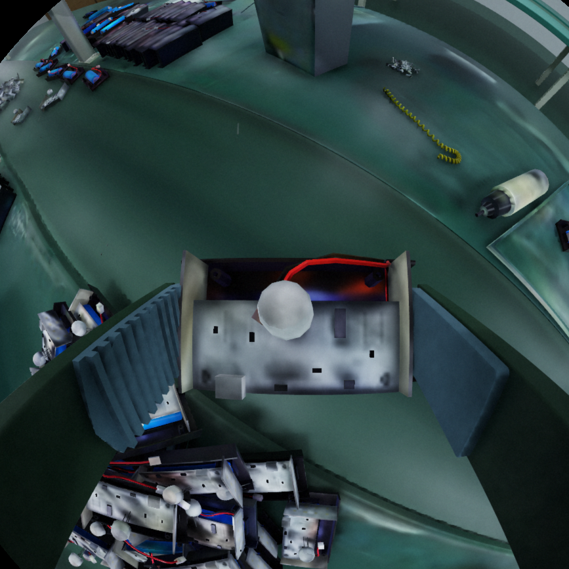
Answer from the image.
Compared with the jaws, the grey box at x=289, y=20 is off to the left.
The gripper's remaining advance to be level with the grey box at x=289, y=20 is 9 inches.
